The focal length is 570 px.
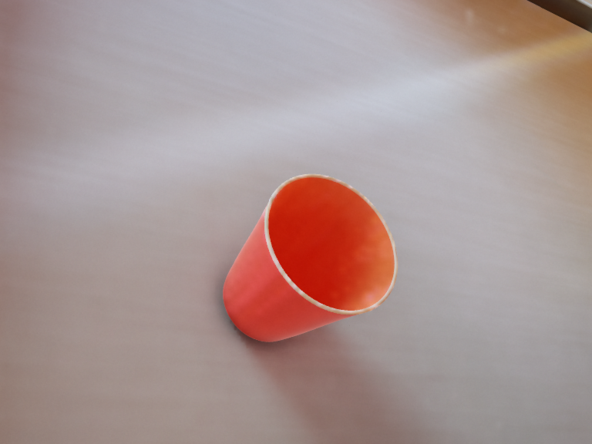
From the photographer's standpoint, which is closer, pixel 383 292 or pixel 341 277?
pixel 383 292

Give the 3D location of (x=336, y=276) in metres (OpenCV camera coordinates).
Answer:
(0.023, 0.031, 0.332)

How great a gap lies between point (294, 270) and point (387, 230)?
75 millimetres

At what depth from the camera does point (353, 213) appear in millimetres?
314

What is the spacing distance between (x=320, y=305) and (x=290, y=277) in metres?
0.100

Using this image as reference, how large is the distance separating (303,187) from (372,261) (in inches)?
2.17

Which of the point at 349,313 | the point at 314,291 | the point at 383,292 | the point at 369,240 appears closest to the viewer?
the point at 349,313

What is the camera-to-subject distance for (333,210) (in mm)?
317

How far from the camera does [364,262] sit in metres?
0.315

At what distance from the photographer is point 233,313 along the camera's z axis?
0.319 m

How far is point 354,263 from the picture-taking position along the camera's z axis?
32.1 centimetres

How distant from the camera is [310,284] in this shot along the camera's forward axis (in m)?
0.349

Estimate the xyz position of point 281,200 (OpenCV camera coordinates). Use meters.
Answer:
(-0.007, -0.011, 0.299)

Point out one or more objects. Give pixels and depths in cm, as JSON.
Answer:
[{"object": "orange-red plastic cup", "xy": [337, 240], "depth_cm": 32.8}]

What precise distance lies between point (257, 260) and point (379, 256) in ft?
0.230

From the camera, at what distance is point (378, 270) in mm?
304

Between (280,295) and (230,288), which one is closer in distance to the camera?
(280,295)

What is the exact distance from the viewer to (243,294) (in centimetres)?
29.9
